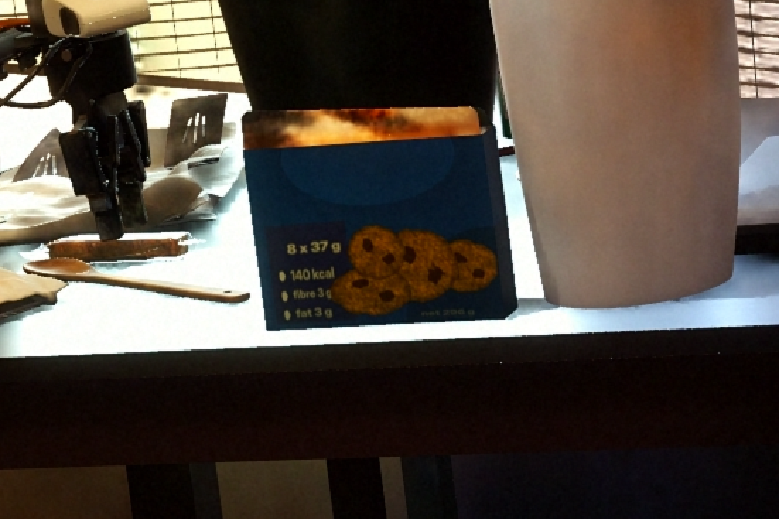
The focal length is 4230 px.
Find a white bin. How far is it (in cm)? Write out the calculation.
Location: (641, 229)
Opposite edges: (504, 95), (739, 57)
Size in pixels = √((739 − 504)² + (95 − 57)²) = 238 px
Actual size ≈ 17.9 cm
Depth = focal length × actual size ÷ size in pixels = 4230 × 17.9 ÷ 238 = 318.1 cm
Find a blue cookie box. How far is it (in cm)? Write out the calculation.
Location: (389, 231)
Opposite edges: (251, 221), (505, 208)
Size in pixels = √((505 − 251)² + (221 − 208)²) = 254 px
Actual size ≈ 20.0 cm
Depth = focal length × actual size ÷ size in pixels = 4230 × 20.0 ÷ 254 = 333.1 cm
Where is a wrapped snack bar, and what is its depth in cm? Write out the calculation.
Location: (176, 241)
Opposite edges: (32, 250), (196, 245)
Size in pixels = √((196 − 32)² + (250 − 245)²) = 164 px
Actual size ≈ 14.5 cm
Depth = focal length × actual size ÷ size in pixels = 4230 × 14.5 ÷ 164 = 374.0 cm
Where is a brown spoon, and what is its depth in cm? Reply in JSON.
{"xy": [69, 272], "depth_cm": 360.3}
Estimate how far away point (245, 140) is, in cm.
325.7
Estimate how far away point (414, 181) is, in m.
3.215
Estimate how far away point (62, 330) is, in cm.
338.8
